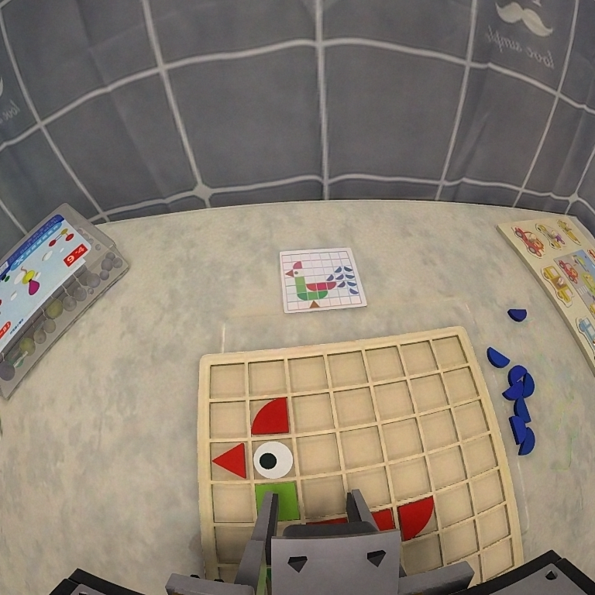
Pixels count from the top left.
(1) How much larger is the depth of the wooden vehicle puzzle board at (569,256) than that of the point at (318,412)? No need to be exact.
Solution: 9 centimetres
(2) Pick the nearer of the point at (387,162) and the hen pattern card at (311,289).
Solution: the hen pattern card at (311,289)
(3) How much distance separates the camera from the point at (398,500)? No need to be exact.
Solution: 15 centimetres
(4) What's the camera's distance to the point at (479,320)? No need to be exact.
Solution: 23 centimetres
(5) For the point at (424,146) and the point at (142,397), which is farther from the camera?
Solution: the point at (424,146)
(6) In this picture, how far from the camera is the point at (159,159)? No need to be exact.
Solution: 29 centimetres
